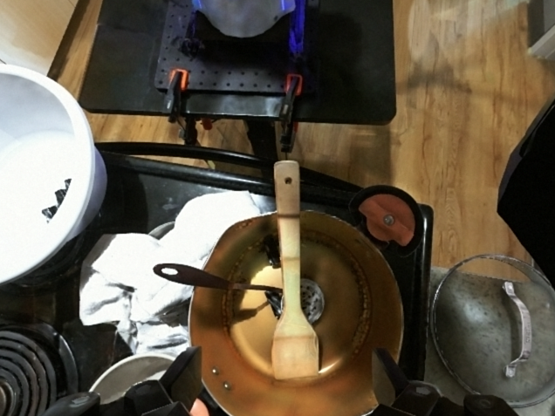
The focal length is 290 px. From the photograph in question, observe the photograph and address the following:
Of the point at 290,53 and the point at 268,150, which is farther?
the point at 268,150

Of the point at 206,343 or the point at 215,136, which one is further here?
the point at 215,136

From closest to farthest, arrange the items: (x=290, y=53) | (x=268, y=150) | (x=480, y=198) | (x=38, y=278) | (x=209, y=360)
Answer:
1. (x=209, y=360)
2. (x=38, y=278)
3. (x=290, y=53)
4. (x=268, y=150)
5. (x=480, y=198)

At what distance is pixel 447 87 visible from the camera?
1483mm

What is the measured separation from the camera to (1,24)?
1.30 metres

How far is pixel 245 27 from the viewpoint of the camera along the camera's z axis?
1.671 ft

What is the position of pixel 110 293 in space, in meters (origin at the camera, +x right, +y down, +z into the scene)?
(-0.221, 0.114, 0.422)

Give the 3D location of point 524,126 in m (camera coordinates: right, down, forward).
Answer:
(1.286, -0.423, 1.410)

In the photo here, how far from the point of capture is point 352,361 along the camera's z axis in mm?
400

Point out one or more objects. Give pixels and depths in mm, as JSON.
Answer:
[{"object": "slotted spoon", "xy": [195, 274], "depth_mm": 310}, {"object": "glass pot lid", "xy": [491, 295], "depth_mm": 442}, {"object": "wooden spatula", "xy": [297, 333], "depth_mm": 381}, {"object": "black curved bar", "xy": [145, 147], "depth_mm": 587}]

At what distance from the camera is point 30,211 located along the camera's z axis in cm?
48.9

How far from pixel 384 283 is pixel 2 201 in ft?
1.91

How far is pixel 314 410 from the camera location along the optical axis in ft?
1.09

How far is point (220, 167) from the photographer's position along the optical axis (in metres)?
1.47

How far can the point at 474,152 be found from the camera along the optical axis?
4.591 ft

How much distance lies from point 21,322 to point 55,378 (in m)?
0.10

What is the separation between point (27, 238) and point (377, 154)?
133.7cm

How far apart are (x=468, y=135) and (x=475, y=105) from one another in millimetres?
181
